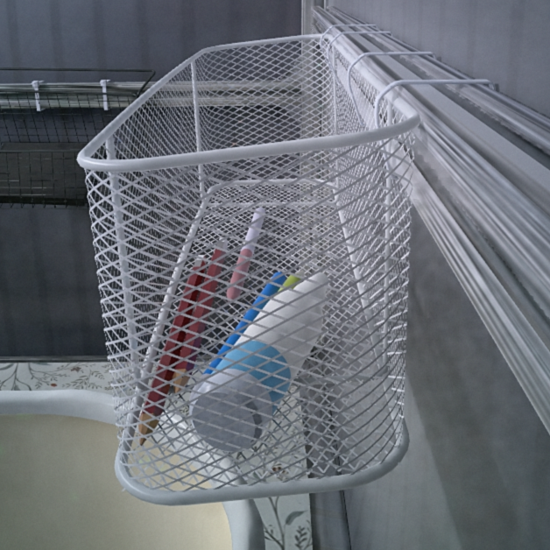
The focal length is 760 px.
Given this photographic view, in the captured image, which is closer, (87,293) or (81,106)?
(81,106)

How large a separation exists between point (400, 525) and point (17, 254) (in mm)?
768

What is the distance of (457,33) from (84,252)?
0.87 meters

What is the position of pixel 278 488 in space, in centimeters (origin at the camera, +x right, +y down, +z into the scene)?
(0.1, 6.5, 23.2)

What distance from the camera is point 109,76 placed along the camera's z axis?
39.50 inches

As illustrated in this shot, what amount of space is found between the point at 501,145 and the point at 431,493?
28.4cm

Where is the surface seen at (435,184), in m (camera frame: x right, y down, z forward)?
(0.046, -0.026, 0.215)

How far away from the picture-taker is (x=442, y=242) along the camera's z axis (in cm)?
18.0

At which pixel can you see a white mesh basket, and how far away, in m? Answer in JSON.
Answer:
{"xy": [352, 482], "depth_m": 0.233}

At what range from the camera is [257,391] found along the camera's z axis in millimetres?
246

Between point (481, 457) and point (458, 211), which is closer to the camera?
point (458, 211)

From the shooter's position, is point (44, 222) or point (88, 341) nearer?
point (44, 222)

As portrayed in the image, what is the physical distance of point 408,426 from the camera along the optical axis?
1.555 ft

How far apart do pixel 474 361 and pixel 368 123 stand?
0.11 meters

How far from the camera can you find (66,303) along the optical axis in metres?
1.12

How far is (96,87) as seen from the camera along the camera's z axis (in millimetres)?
983

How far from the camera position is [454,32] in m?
0.31

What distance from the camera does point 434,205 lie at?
0.623 feet
